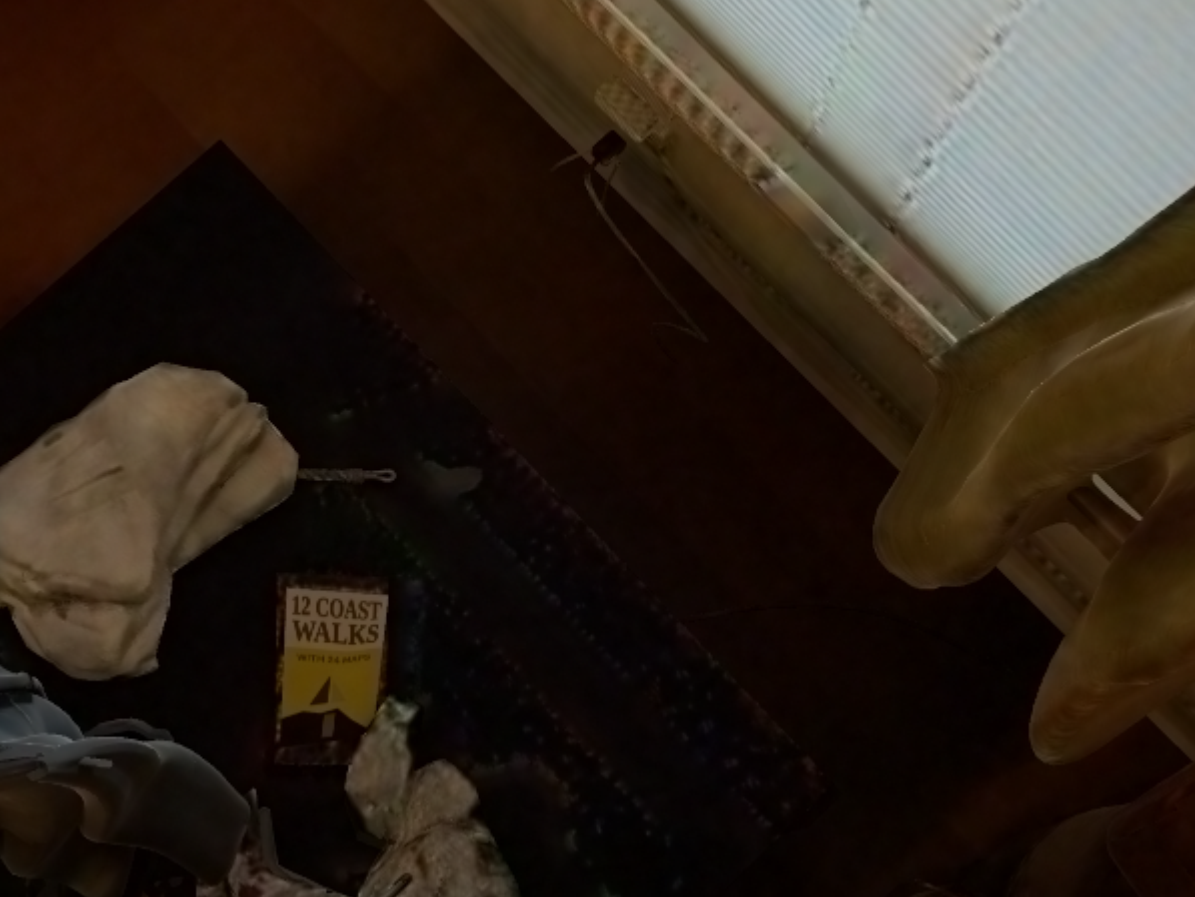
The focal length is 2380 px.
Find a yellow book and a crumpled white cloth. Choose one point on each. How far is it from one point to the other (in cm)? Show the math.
Yellow book: at (327, 647), depth ≈ 230.5 cm
Crumpled white cloth: at (169, 479), depth ≈ 231.1 cm
Offset in the image plane ≈ 22.4 cm
Depth offset = 231.1 − 230.5 = 0.6 cm
Straight-line distance = √(offset in the image plane² + depth offset²) = √(22.4² + 0.6²) = 22.4 cm
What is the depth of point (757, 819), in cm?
230.8
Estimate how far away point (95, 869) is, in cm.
158.5
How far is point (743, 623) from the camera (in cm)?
280.3
